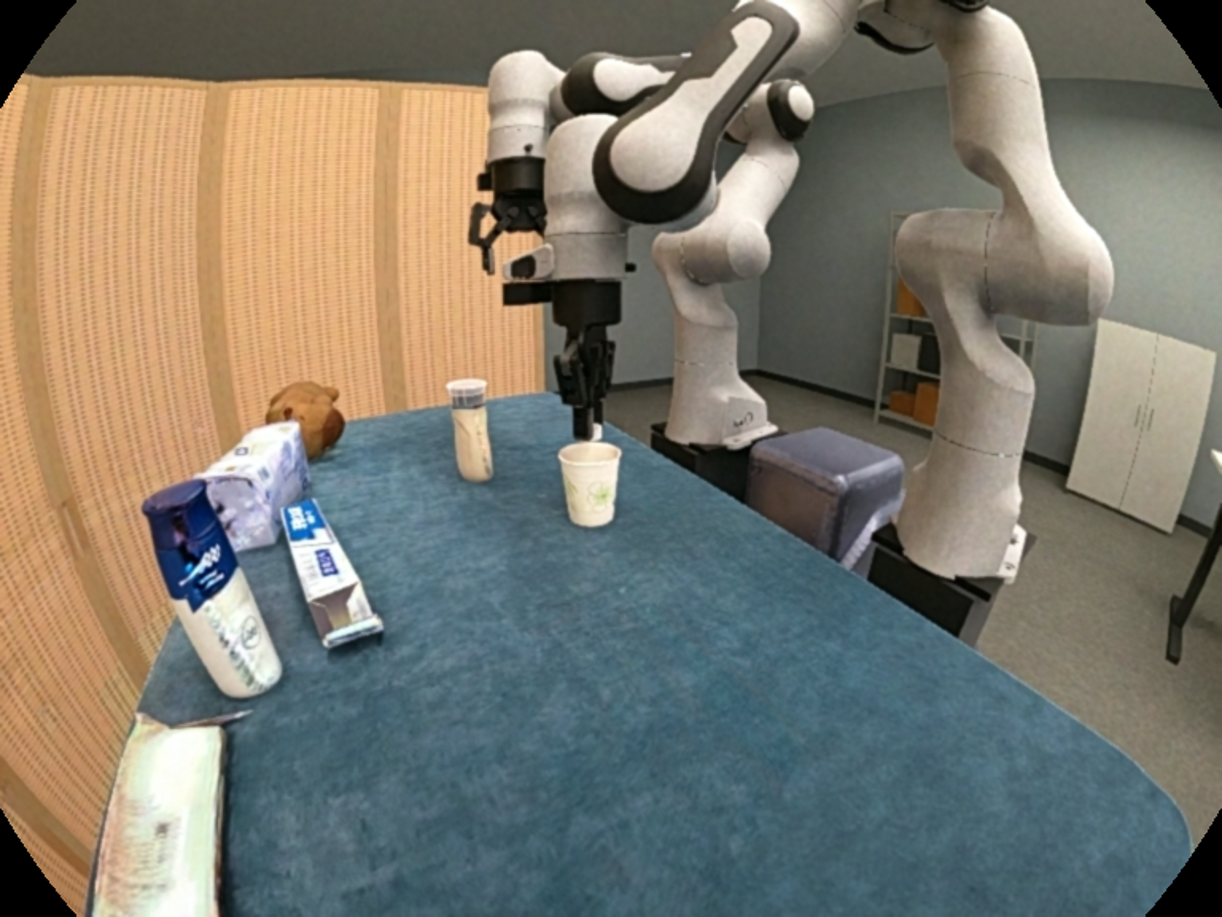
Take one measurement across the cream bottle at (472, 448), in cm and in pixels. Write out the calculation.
True size: about 10.8 cm
Opposite edges: (468, 409), (477, 482)
Size in pixels = sqrt((477 - 468)^2 + (482 - 409)^2) = 74 px
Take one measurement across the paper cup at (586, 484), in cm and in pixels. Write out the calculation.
True size: about 5.8 cm
Opposite edges: (565, 484), (615, 484)
Size in pixels = 615 - 565 = 50 px
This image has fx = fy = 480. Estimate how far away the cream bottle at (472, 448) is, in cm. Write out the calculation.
Distance = focal length * true size / size in pixels = 480 * 10.8 / 74 = 70.1 cm
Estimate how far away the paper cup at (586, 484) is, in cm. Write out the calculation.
Distance = focal length * true size / size in pixels = 480 * 5.8 / 50 = 55.7 cm
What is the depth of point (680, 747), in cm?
27.9
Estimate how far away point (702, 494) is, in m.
0.652
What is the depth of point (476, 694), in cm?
32.3
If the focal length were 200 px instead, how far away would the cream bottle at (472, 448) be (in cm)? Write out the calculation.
Distance = focal length * true size / size in pixels = 200 * 10.8 / 74 = 29.2 cm
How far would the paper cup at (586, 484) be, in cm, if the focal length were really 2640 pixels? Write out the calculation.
Distance = focal length * true size / size in pixels = 2640 * 5.8 / 50 = 306.2 cm
